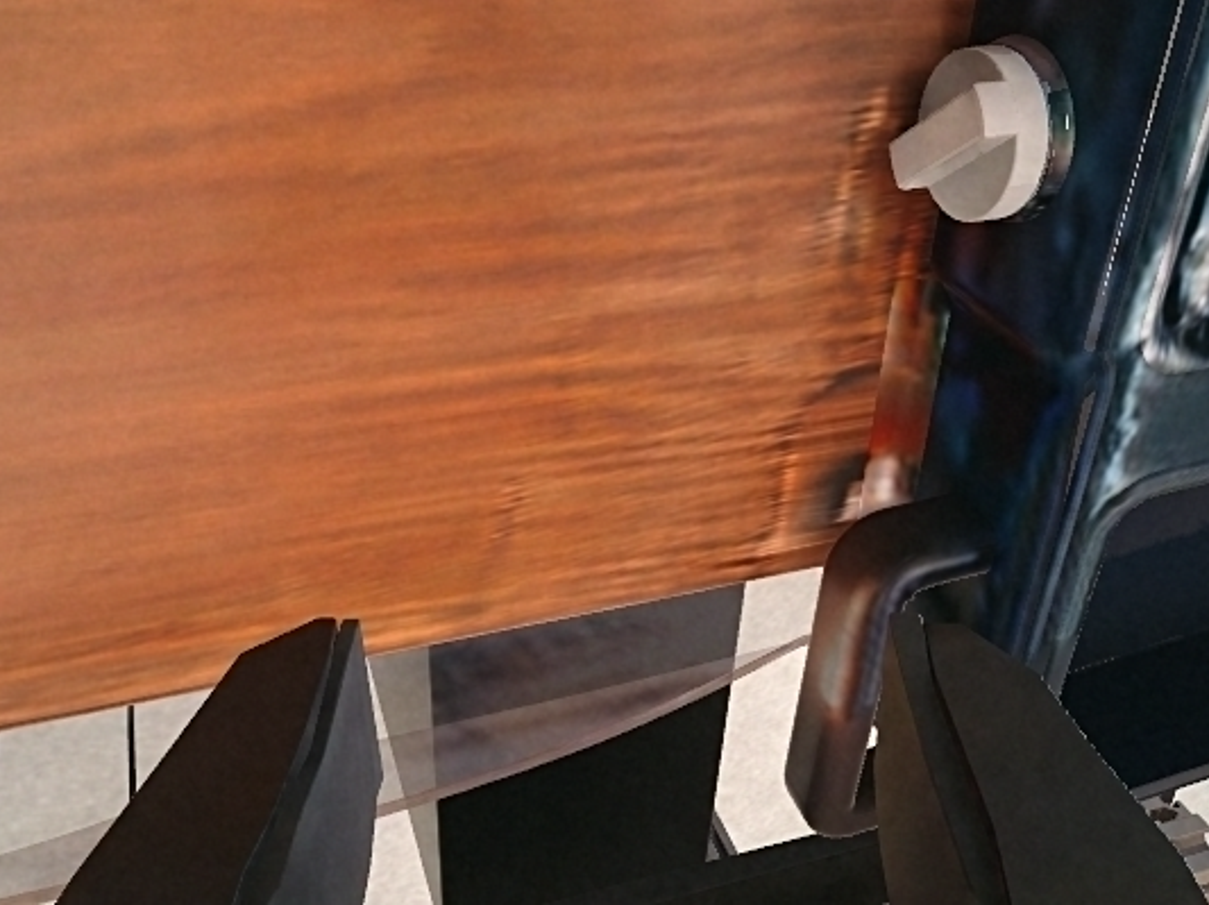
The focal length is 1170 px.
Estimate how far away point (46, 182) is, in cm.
16.4
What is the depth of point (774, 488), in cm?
24.6
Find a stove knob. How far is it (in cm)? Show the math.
Pixel: (999, 144)
Opposite edges: (939, 205), (1025, 61)
Size in pixels = sqrt((1025 - 939)**2 + (205 - 61)**2) = 168 px
Real size ~ 2.8 cm
Distance = focal length * real size / size in pixels = 1170 * 2.8 / 168 = 19.5 cm
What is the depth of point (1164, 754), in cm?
28.8
